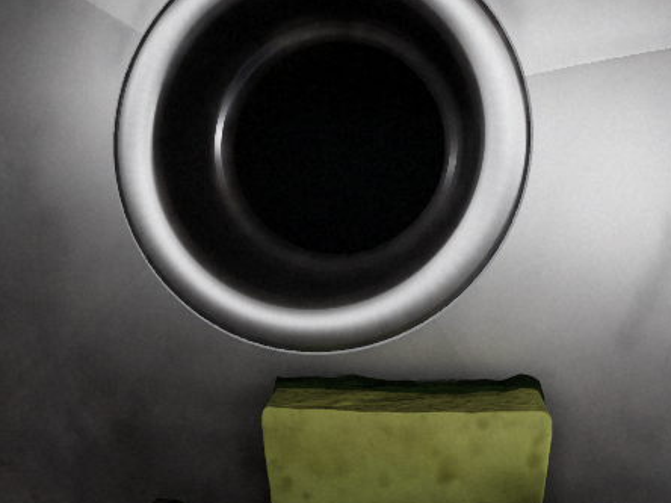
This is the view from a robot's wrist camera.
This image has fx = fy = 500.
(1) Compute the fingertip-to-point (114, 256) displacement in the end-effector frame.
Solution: In gripper coordinates, the offset from the fingertips to point (114, 256) is 3.1 inches to the left, 1.6 inches up and 1.6 inches forward.
